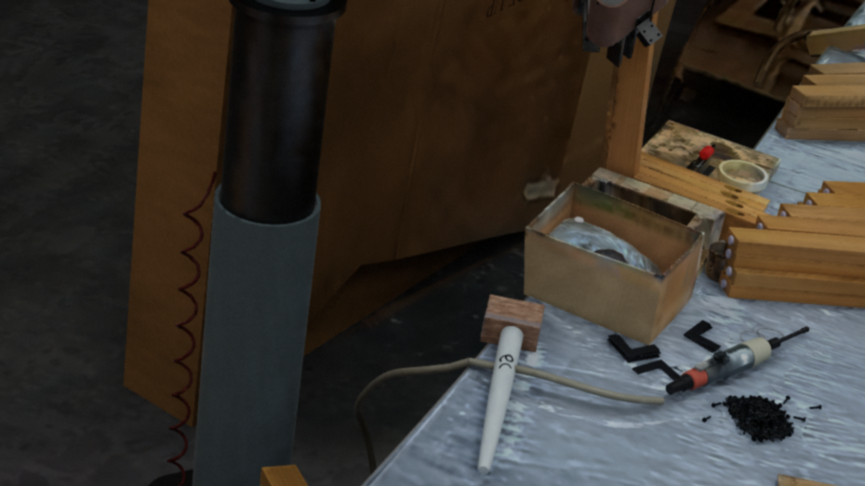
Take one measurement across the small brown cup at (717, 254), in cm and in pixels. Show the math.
Real size ≈ 7.2 cm
Edges: (712, 280), (720, 240)
Size in pixels = √((720 − 712)² + (280 − 240)²) = 41 px
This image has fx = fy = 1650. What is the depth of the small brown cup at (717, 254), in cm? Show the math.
Depth = focal length × real size ÷ size in pixels = 1650 × 7.2 ÷ 41 = 289.8 cm
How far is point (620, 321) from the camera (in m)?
2.642
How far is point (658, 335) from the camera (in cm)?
266.7
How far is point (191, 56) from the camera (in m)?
3.089
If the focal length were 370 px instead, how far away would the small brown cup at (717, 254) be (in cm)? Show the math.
Depth = focal length × real size ÷ size in pixels = 370 × 7.2 ÷ 41 = 65.0 cm
